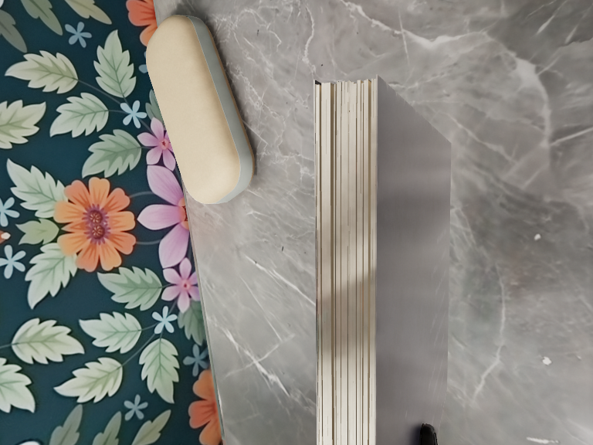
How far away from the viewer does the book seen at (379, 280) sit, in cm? around 10.6 cm
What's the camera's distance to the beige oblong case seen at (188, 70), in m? around 0.461 m
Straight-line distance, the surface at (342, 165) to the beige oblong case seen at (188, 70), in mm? around 393 mm
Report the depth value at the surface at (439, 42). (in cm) around 33.1 cm
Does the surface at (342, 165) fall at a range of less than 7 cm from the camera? no
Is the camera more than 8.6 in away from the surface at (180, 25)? yes
